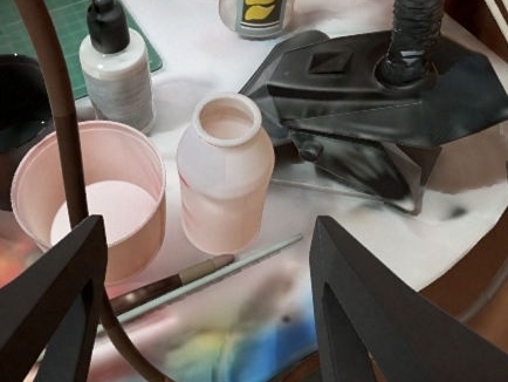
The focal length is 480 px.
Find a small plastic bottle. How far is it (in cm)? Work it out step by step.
Pixel: (241, 162)
Edges: (179, 177), (273, 168)
Apparent span = sqrt((273 - 179)^2 + (177 - 168)^2) = 94 px
True span ≈ 3.8 cm
Depth = focal length * true span / apparent span = 480 * 3.8 / 94 = 19.4 cm
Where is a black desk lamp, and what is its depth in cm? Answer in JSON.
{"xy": [389, 89], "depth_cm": 20.4}
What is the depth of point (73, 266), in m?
0.09
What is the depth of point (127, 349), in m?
0.15
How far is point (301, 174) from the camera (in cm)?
25.6
